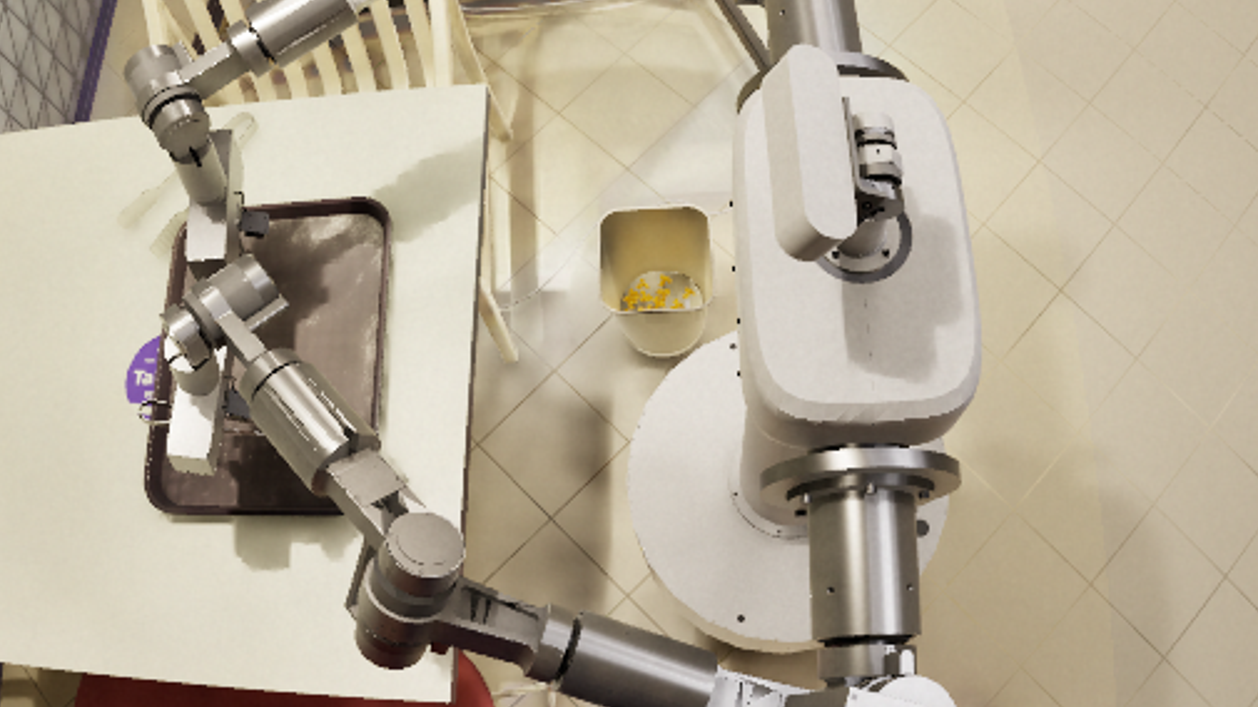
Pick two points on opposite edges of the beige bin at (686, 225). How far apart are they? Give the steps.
True size ≈ 20.2 cm
Edge pixels: (598, 280), (714, 280)
Size in the image = 714 - 598 = 116 px
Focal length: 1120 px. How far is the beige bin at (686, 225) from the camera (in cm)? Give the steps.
Depth = focal length * true size / size in the image = 1120 * 20.2 / 116 = 195.0 cm
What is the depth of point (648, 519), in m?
1.704
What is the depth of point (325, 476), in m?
0.897
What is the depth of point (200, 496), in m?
1.356
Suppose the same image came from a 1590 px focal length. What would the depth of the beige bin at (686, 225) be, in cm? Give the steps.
Depth = focal length * true size / size in the image = 1590 * 20.2 / 116 = 276.9 cm
